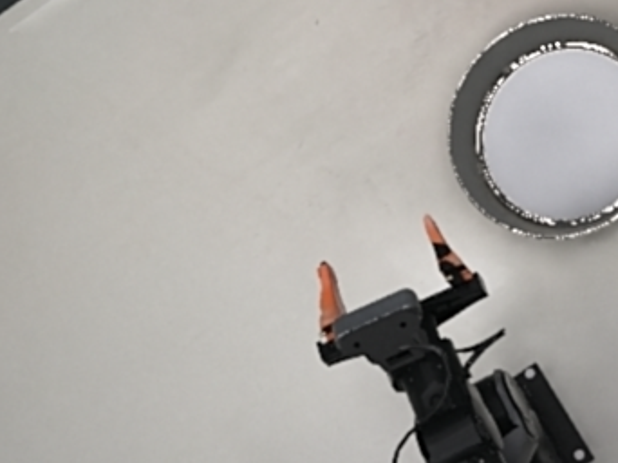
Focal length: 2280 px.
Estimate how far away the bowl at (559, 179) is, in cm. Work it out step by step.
Physical size ~ 23.4 cm
Opposite edges: (511, 231), (602, 20)
Apparent size = sqrt((602 - 511)**2 + (231 - 20)**2) = 230 px
Distance from the camera = focal length * physical size / apparent size = 2280 * 23.4 / 230 = 232.0 cm
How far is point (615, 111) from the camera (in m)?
2.321
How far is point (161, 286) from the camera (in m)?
2.420
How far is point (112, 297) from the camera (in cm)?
243.3
